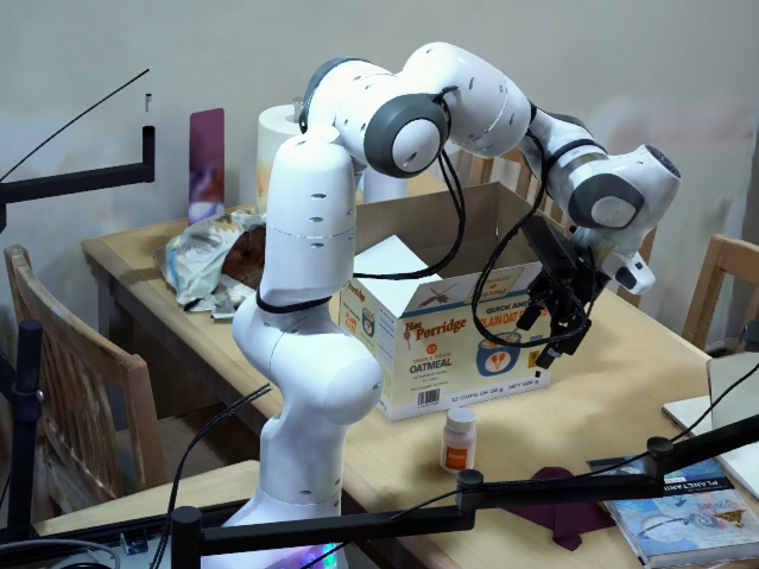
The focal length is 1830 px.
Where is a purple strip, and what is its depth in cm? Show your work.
Pixel: (210, 124)
Edge pixels: (188, 167), (224, 167)
Span in pixels = 224 - 188 = 36 px
Actual span: about 6.9 cm
Distance = focal length * actual span / span in pixels = 1830 * 6.9 / 36 = 350.8 cm
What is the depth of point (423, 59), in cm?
224.6
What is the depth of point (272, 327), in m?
2.309
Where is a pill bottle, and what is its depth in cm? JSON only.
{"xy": [454, 459], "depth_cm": 274.0}
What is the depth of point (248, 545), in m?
1.951
